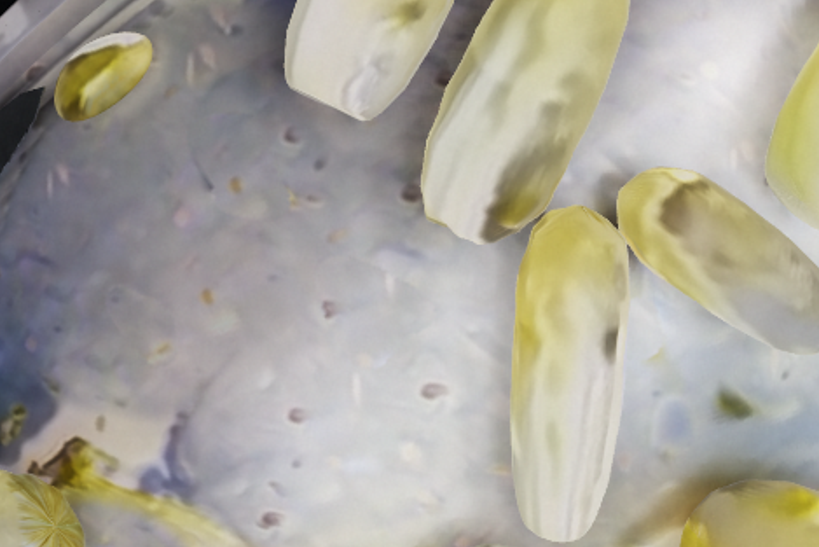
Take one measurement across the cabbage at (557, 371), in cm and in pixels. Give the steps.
Physical span ≈ 4.2 cm
Endpoints: (511, 369), (625, 376)
Span in the image = √((625 - 511)² + (376 - 369)²) = 114 px
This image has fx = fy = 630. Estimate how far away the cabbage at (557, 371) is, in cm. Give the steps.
Distance = focal length · physical span / span in the image = 630 · 4.2 / 114 = 23.2 cm
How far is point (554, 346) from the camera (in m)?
0.211
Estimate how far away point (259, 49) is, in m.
0.237
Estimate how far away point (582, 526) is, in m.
0.227
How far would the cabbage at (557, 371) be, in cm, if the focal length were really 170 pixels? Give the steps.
Distance = focal length · physical span / span in the image = 170 · 4.2 / 114 = 6.3 cm
